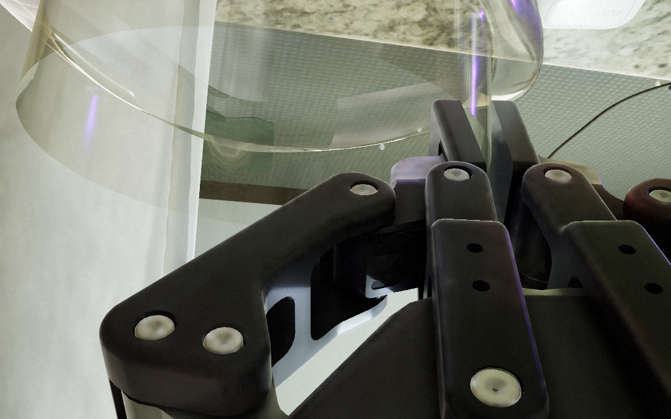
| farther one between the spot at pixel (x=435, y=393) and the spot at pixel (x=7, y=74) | spot at pixel (x=7, y=74) |
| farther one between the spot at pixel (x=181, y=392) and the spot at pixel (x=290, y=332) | spot at pixel (x=290, y=332) |
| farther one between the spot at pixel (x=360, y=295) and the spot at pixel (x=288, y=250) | spot at pixel (x=360, y=295) |
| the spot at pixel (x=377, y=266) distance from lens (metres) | 0.125 |
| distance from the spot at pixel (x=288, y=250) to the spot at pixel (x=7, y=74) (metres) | 0.159 |
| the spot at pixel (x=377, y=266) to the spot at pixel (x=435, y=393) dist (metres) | 0.043 |
